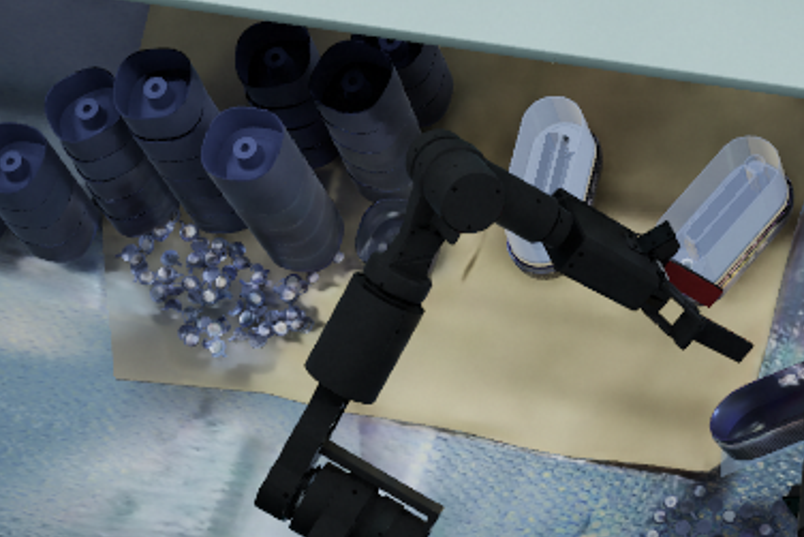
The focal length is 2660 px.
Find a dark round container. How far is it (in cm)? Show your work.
Pixel: (142, 95)
Opposite edges: (158, 49), (158, 139)
Span in pixels = 139 - 49 = 90 px
True span ~ 9.2 cm
Distance from the camera = focal length * true span / span in pixels = 2660 * 9.2 / 90 = 271.9 cm
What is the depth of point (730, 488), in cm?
264.0
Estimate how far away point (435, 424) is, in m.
2.722
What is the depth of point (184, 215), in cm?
288.1
